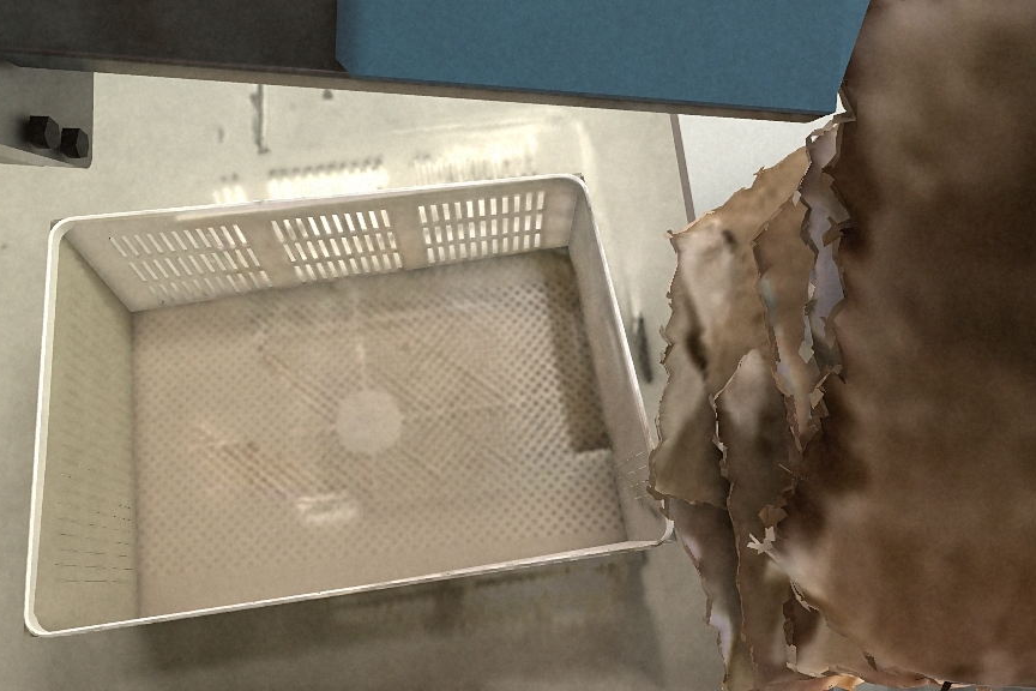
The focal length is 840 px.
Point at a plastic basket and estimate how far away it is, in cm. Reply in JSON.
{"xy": [287, 490], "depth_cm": 98.9}
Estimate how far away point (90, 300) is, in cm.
95.6
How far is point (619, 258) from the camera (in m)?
1.096
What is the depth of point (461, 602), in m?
0.952
